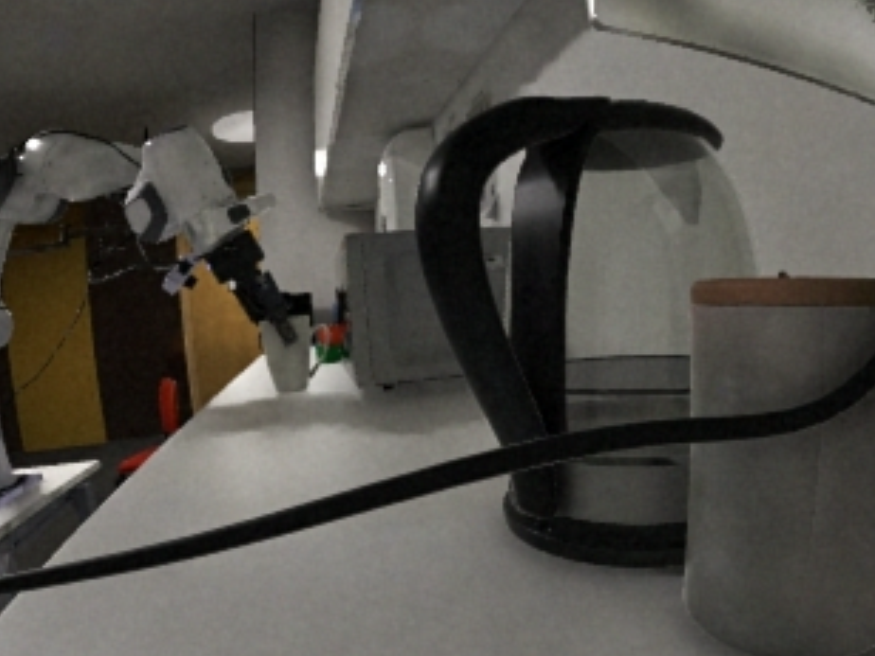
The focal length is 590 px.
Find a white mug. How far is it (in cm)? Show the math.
Pixel: (291, 367)
Edges: (292, 318), (303, 391)
Span in pixels = sqrt((303 - 292)**2 + (391 - 318)**2) = 74 px
Actual span ~ 10.3 cm
Depth = focal length * actual span / span in pixels = 590 * 10.3 / 74 = 82.1 cm
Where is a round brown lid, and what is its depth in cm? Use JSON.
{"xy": [805, 288], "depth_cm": 15.5}
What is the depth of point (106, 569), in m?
0.148
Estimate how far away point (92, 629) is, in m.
0.226
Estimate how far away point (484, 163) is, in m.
0.230
